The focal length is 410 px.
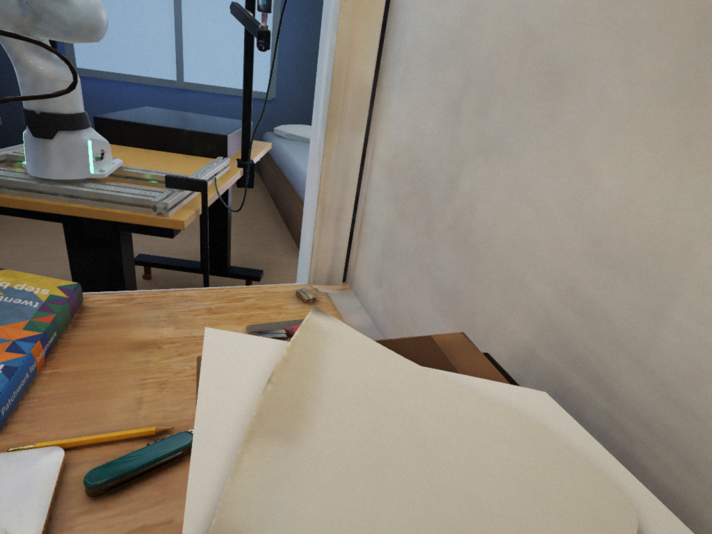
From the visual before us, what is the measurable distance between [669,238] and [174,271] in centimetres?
222.2

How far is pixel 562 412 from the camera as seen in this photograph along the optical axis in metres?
0.258

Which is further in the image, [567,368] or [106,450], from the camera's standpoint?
[106,450]

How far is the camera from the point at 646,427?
0.846ft

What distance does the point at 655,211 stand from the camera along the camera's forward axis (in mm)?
251

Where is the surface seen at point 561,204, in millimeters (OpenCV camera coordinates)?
(157, -48, 314)

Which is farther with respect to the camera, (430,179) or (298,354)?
(430,179)

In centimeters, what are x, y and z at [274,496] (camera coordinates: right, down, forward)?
(-3.5, 9.8, 17.6)

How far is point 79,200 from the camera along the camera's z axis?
92.7cm

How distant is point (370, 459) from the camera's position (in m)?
0.198

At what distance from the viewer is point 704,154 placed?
0.741ft

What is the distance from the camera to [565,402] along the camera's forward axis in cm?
31.4

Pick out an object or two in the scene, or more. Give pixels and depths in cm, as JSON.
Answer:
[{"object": "yellow pencil", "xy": [113, 435], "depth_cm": 39.3}, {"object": "teal pocket knife", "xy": [101, 482], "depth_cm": 34.2}]

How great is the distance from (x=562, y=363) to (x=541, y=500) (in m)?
0.146

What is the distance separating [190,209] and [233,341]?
2.702 ft

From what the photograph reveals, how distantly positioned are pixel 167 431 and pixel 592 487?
377 millimetres

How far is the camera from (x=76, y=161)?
3.044 ft

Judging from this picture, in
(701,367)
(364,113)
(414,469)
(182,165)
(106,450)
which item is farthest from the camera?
(182,165)
